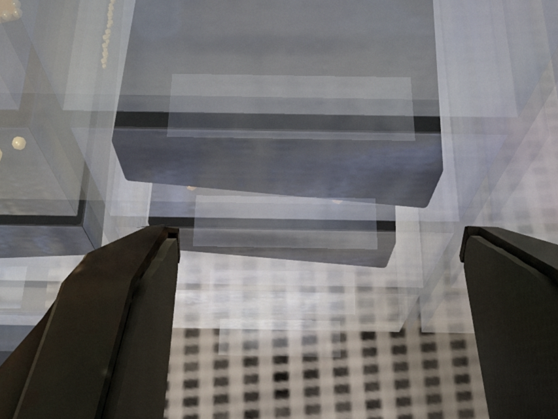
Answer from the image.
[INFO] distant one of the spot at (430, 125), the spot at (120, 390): spot at (430, 125)
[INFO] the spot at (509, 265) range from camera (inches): 4
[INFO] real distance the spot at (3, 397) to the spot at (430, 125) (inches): 3
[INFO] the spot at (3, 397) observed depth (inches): 3
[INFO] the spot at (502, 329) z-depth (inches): 4
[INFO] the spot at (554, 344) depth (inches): 3
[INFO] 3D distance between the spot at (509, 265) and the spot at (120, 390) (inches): 2
